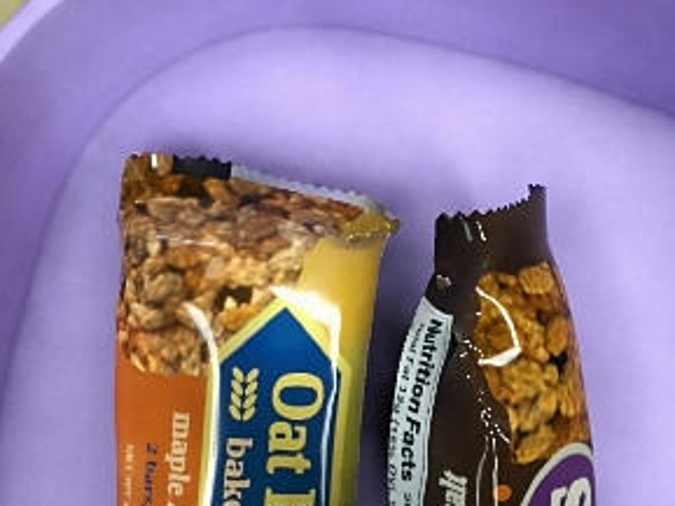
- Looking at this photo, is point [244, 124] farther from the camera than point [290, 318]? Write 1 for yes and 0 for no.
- 1
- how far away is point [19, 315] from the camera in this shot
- 168 mm
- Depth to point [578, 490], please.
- 135 mm
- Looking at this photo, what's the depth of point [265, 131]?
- 168 mm
